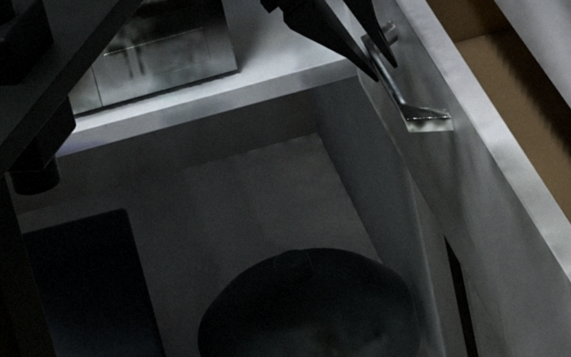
[INFO] camera range to the round black container at (340,337): 2.41 m.
[INFO] the spot at pixel (486,3) z-depth: 2.18 m.
[INFO] the spot at pixel (184,346) camera distance: 2.63 m.
[INFO] viewer distance to the spot at pixel (276,57): 2.28 m.
[INFO] viewer distance to the spot at pixel (265,266): 2.51 m.
[INFO] range to the spot at pixel (65,320): 2.45 m.
[INFO] the spot at pixel (69,307) camera distance: 2.46 m.
[INFO] Euclidean the round black container at (340,337)–the spot at pixel (69,307): 0.25 m.
